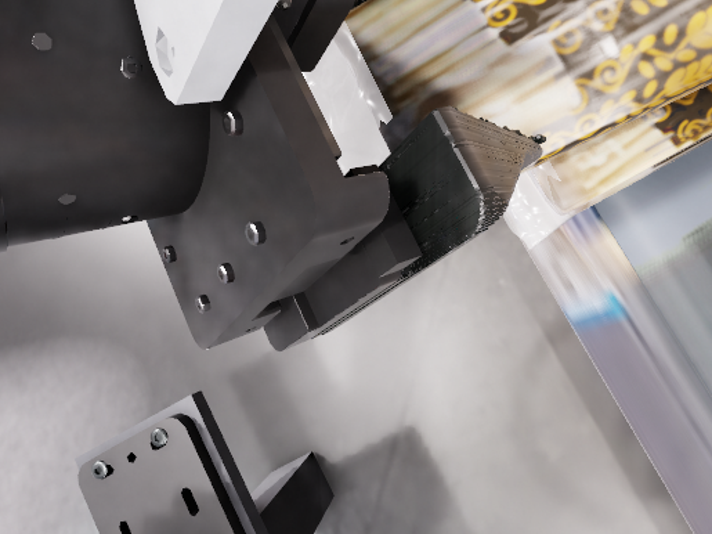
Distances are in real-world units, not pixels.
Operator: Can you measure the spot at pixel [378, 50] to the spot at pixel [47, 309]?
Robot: 47.8 cm.
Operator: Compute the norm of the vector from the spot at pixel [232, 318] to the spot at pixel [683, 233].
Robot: 24.6 cm.
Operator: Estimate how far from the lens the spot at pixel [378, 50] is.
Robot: 15.5 cm.
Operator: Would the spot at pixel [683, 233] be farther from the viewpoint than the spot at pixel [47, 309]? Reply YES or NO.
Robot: NO.
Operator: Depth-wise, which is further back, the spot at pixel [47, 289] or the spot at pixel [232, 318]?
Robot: The spot at pixel [47, 289].
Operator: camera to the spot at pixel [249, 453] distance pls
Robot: 46.3 cm.
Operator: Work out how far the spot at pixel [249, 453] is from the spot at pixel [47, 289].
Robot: 25.5 cm.
